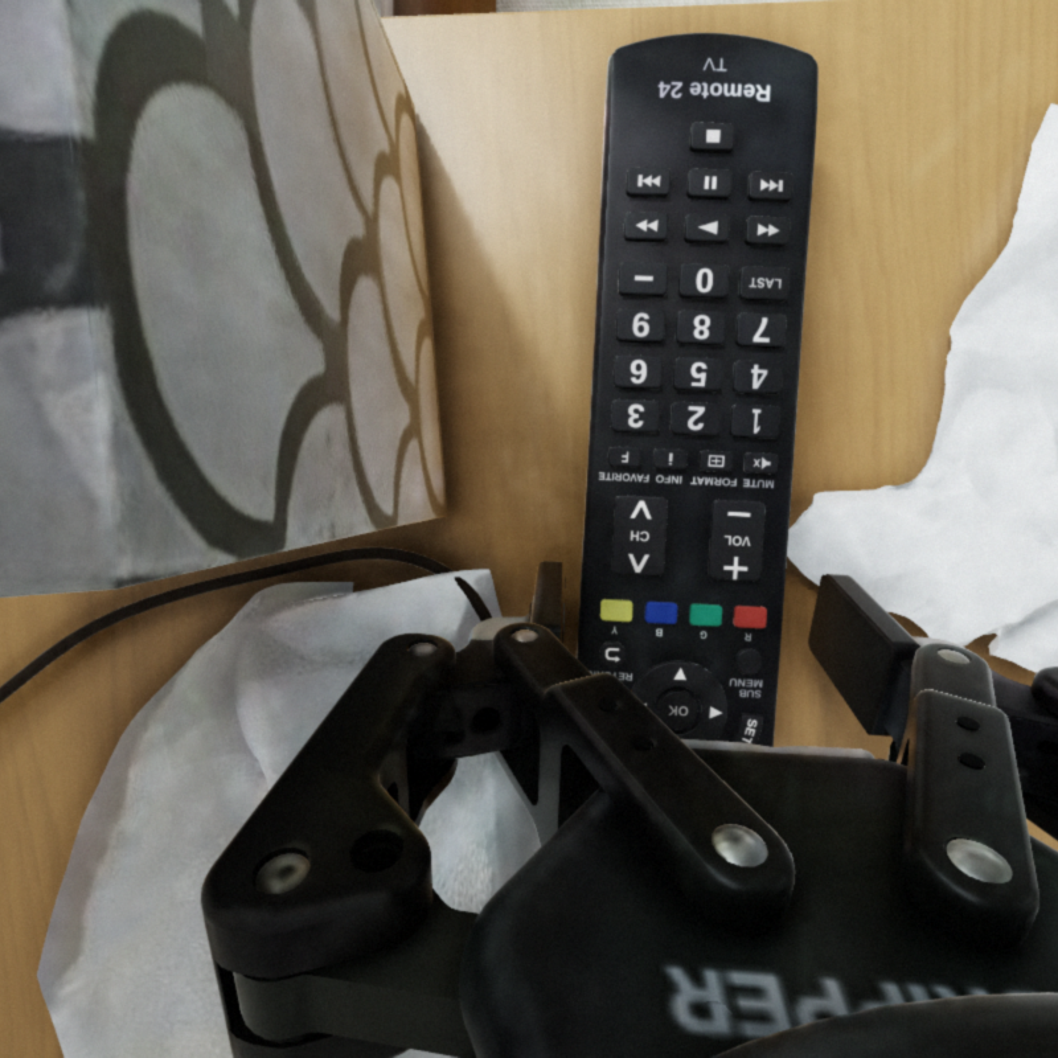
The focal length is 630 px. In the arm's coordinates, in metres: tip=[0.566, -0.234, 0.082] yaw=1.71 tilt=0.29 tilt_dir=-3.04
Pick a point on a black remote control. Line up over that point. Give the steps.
Black remote control: pixel (733, 253)
Spot straight below the gripper: (680, 588)
Gap right in the image ≈ 0.004 m
Gap up in the image ≈ 0.083 m
Image right, in the arm's axes = (cos(yaw), sin(yaw)) = (cos(1.71), sin(1.71)) = (-0.139, 0.990)
Image up, in the arm's axes = (-sin(yaw), cos(yaw)) = (-0.990, -0.139)
Move = gap right * image right + gap up * image up = 0.004 * (-0.139, 0.990) + 0.083 * (-0.990, -0.139) = (-0.083, -0.008) m
Target = tip + move = (0.566, -0.234) + (-0.083, -0.008) = (0.483, -0.242) m
Length of the move = sqrt((-0.083)^2 + (-0.008)^2) = 0.083 m
Lined up already (within 0.02 m)? 0.083 >= 0.02, so no
